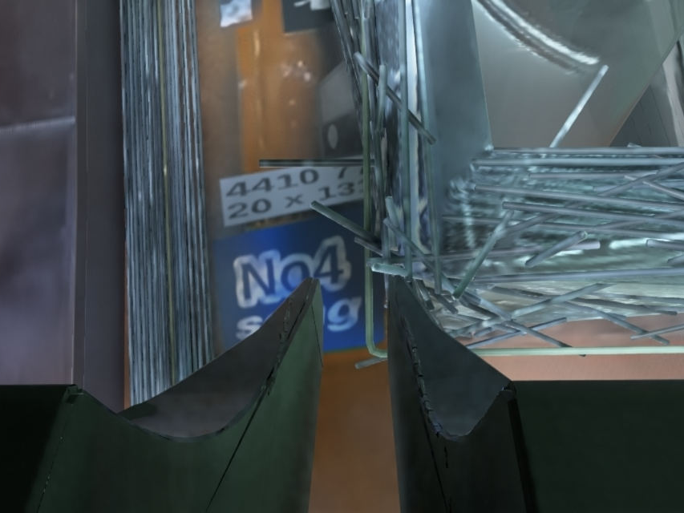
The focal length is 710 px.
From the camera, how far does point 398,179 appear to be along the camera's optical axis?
0.575 feet

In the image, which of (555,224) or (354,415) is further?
(354,415)

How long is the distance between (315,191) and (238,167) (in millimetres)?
48

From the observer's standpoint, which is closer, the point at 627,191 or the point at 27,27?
the point at 627,191

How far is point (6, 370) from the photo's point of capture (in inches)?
13.55

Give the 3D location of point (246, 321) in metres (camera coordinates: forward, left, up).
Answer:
(0.386, 0.052, -0.035)

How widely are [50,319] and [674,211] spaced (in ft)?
0.932

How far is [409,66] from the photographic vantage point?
6.95 inches

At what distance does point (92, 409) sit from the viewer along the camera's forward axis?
39 mm

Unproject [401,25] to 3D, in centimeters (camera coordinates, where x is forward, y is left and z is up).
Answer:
(17.5, -1.5, 5.7)

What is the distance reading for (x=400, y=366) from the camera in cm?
10.8

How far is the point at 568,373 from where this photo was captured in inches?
13.94

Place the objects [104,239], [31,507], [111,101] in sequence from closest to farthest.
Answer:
[31,507] < [104,239] < [111,101]

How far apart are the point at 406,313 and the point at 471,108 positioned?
87 mm

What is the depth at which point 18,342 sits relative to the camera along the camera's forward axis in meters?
0.346

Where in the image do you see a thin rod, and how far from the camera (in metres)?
[160, 198], 0.401 metres

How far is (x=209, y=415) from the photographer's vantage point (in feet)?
0.251

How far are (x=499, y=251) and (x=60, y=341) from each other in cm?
24.6
